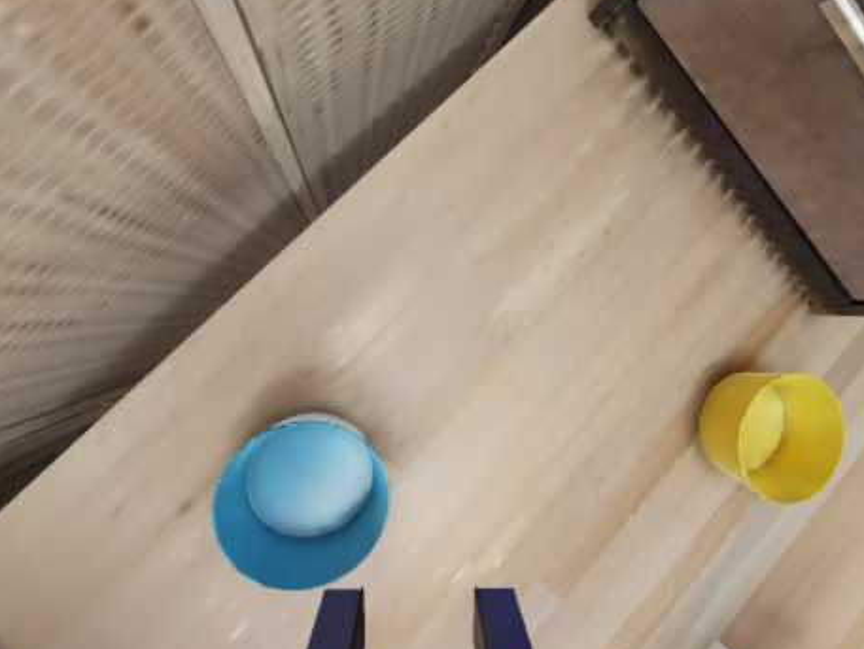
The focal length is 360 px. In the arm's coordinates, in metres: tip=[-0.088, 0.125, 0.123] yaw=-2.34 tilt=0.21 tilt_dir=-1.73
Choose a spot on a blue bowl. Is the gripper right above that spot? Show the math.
Blue bowl: at (278, 525)
Where the gripper would land: (378, 417)
Offset right in the image ≈ -0.078 m
Offset up in the image ≈ -0.079 m
Image right, in the arm's axes = (cos(yaw), sin(yaw)) = (cos(-2.34), sin(-2.34)) = (-0.696, -0.718)
Image up, in the arm's axes = (-sin(yaw), cos(yaw)) = (0.718, -0.696)
Move = offset right × image right + offset up × image up = -0.078 × (-0.696, -0.718) + (-0.079) × (0.718, -0.696) = (-0.002, 0.111) m
New position = tip + move = (-0.088, 0.125) + (-0.002, 0.111) = (-0.090, 0.236) m
Distance to move = √((-0.002)² + 0.111²) = 0.111 m
Lined up (within 0.02 m)? 0.111 ≥ 0.02, so no
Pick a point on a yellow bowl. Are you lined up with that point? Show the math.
Yellow bowl: at (804, 451)
Where the gripper would land: (378, 417)
Offset right in the image ≈ 0.408 m
Offset up in the image ≈ -0.049 m
Image right, in the arm's axes = (cos(yaw), sin(yaw)) = (cos(-2.34), sin(-2.34)) = (-0.696, -0.718)
Image up, in the arm's axes = (-sin(yaw), cos(yaw)) = (0.718, -0.696)
Move = offset right × image right + offset up × image up = 0.408 × (-0.696, -0.718) + (-0.049) × (0.718, -0.696) = (-0.319, -0.259) m
New position = tip + move = (-0.088, 0.125) + (-0.319, -0.259) = (-0.407, -0.134) m
Distance to move = √((-0.319)² + (-0.259)²) = 0.411 m
Lined up (within 0.02 m)? 0.411 ≥ 0.02, so no
